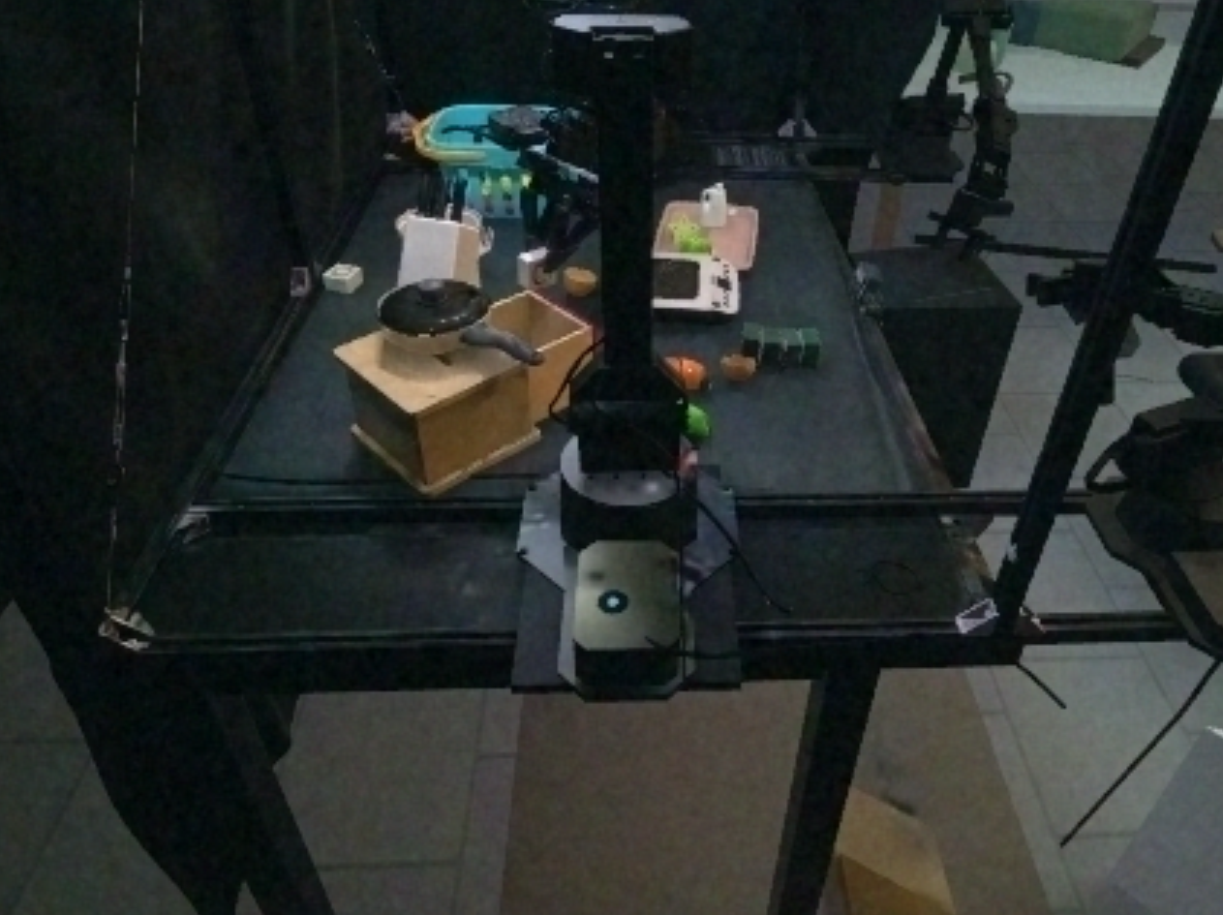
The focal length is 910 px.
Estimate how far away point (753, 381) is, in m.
1.104
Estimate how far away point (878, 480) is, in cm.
96.7
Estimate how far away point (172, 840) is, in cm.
92.2
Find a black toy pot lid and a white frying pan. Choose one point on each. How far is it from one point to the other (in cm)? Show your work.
Black toy pot lid: pixel (416, 318), depth: about 89.9 cm
White frying pan: pixel (483, 341), depth: about 89.9 cm
Offset across the image: about 7.0 cm
Depth offset = 89.9 - 89.9 = 0.0 cm
Total distance = sqrt(offset across the image^2 + depth offset^2) = sqrt(7.0^2 + 0.0^2) = 7.0 cm
